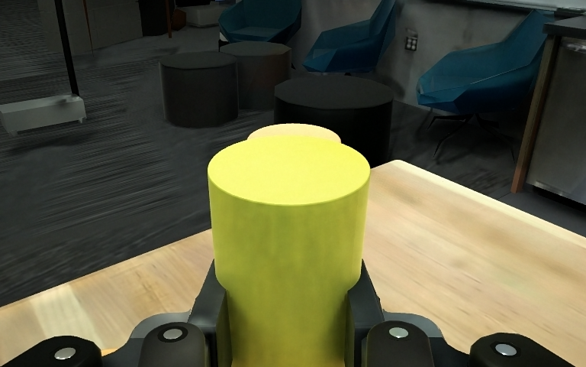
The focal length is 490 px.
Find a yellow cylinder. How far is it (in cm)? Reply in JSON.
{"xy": [274, 193], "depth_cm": 10.3}
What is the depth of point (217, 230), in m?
0.113
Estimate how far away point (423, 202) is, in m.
0.466
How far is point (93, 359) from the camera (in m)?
0.089
